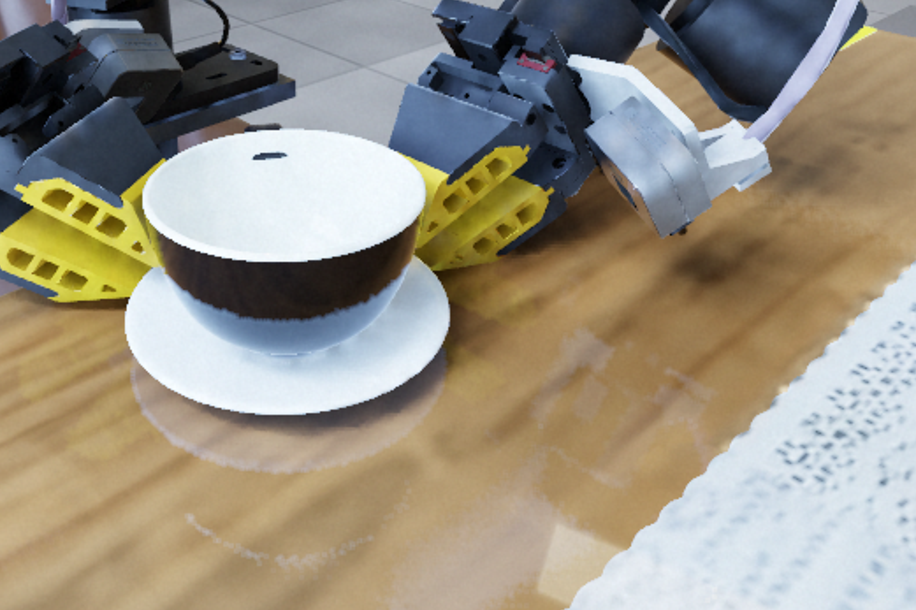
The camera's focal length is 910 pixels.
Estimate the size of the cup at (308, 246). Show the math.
Actual size ≈ 9.3 cm
Edges: (145, 219), (409, 263)
Size in pixels = √((409 - 145)² + (263 - 219)²) = 268 px
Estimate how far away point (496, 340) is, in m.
0.370
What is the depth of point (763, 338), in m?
0.370
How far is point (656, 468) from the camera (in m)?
0.307
